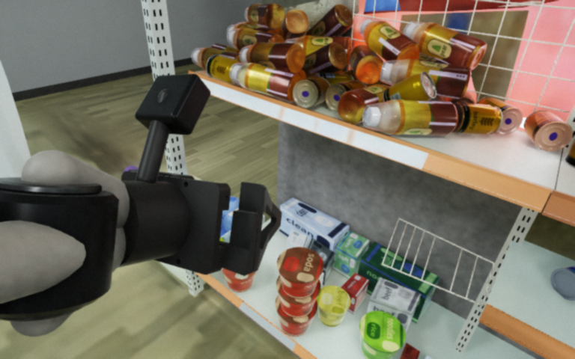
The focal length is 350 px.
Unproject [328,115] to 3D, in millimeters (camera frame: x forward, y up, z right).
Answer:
(807, 148, 94)

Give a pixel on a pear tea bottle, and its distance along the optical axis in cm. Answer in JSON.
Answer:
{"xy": [459, 43], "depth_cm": 76.7}

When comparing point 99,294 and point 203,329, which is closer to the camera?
point 99,294

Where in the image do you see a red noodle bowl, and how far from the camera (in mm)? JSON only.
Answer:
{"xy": [307, 271], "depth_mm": 1043}

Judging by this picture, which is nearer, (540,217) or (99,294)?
(99,294)

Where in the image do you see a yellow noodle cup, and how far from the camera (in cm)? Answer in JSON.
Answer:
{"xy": [331, 298], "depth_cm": 122.0}

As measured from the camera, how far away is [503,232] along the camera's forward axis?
1.063 meters

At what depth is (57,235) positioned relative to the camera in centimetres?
14.1

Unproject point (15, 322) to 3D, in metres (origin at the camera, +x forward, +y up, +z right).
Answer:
(0.155, -0.063, -0.121)

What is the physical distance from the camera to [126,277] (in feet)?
5.148

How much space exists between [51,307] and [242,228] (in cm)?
13.2

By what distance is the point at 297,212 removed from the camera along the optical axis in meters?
1.520

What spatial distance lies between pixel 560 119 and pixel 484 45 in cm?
21.7

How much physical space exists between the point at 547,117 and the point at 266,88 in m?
0.614

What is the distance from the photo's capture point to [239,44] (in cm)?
101.3

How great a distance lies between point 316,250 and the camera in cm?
141.4

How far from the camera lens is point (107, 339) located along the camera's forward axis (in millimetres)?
1316

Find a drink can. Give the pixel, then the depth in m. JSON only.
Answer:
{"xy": [544, 138], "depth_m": 0.718}

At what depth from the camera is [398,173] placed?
3.983 feet

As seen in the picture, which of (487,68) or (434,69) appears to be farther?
(487,68)

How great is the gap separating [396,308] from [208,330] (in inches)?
28.37

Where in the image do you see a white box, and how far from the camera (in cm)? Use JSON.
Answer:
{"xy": [390, 295], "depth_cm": 117.2}

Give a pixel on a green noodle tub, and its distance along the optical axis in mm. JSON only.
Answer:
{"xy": [381, 342], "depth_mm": 1073}
